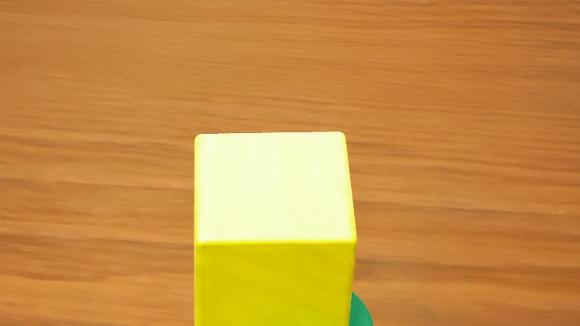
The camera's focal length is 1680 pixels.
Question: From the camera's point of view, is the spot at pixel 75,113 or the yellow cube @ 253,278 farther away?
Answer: spot at pixel 75,113

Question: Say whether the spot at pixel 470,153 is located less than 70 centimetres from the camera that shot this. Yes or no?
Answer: Yes

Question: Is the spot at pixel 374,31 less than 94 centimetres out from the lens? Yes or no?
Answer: Yes

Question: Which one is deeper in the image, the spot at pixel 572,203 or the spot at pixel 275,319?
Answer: spot at pixel 572,203

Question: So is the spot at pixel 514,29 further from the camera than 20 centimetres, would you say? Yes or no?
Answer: Yes

